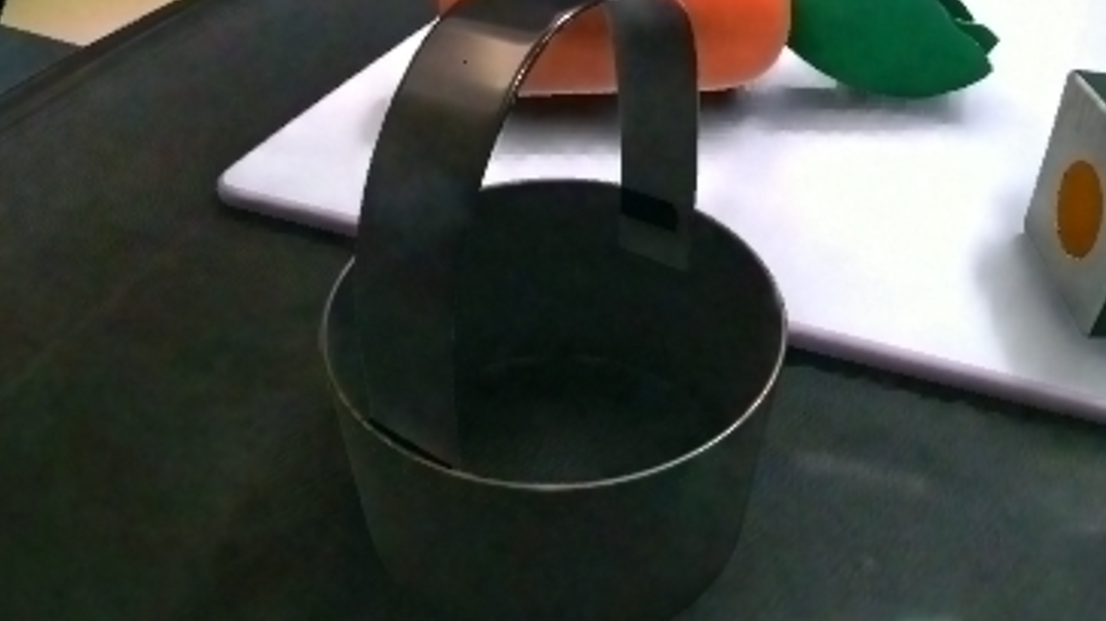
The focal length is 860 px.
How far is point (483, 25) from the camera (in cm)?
7.1
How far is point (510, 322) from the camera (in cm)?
13.7
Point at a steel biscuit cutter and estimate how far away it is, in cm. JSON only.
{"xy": [634, 249], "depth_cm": 12.4}
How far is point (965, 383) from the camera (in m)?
0.128
